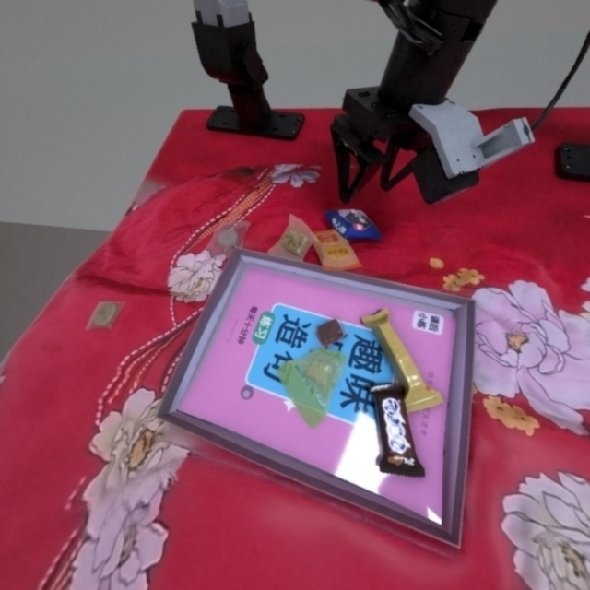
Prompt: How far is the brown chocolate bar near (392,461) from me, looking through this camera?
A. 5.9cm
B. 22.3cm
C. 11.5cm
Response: B. 22.3cm

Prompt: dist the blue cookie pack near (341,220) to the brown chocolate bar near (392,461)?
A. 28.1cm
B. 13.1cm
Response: A. 28.1cm

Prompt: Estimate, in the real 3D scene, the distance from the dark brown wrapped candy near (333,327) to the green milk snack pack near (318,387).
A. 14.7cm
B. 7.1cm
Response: B. 7.1cm

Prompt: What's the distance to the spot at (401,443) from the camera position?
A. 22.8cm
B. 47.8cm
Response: A. 22.8cm

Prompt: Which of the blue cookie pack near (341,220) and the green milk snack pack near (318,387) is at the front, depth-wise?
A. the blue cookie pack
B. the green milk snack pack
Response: B. the green milk snack pack

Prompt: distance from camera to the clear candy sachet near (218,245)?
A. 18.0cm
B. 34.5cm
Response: B. 34.5cm

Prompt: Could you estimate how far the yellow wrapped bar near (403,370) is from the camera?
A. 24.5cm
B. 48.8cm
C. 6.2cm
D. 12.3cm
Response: A. 24.5cm

